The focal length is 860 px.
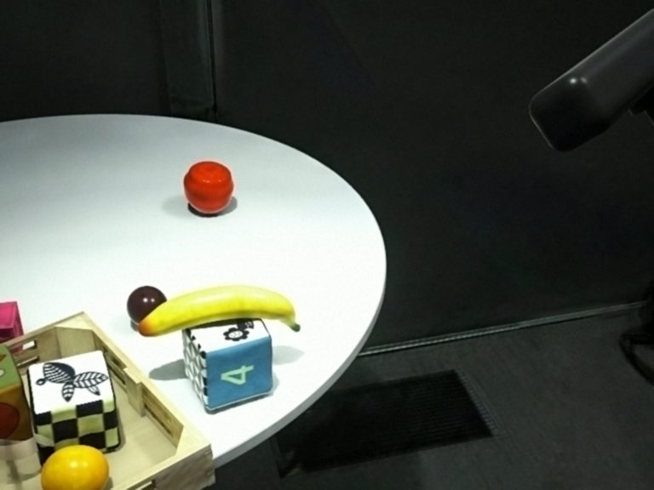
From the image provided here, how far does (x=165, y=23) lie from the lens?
64.49 inches

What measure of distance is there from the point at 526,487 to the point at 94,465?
4.057 feet

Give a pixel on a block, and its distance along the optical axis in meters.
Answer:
[228, 367], 0.922 meters

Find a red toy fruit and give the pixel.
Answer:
[206, 186]

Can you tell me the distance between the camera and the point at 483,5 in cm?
177.4

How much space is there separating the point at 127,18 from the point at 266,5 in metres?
0.267

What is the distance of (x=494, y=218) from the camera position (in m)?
2.070

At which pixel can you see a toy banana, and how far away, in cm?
(192, 316), 93.0 cm

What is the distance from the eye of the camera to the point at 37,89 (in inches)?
65.61

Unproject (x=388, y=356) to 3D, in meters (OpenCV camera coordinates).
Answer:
(0.158, 0.287, 2.192)

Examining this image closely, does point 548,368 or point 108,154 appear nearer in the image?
point 108,154

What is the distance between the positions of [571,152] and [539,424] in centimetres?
64.5

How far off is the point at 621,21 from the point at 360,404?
1.052 m

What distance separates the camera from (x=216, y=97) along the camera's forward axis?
171.6cm

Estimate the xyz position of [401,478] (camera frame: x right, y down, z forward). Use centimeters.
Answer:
(16.0, 50.3, 184.0)

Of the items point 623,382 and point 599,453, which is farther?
point 623,382

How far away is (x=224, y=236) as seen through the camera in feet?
4.161

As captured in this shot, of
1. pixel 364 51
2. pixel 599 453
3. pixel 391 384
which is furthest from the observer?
pixel 391 384

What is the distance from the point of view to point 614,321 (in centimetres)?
232.6

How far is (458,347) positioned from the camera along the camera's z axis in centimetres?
222.7
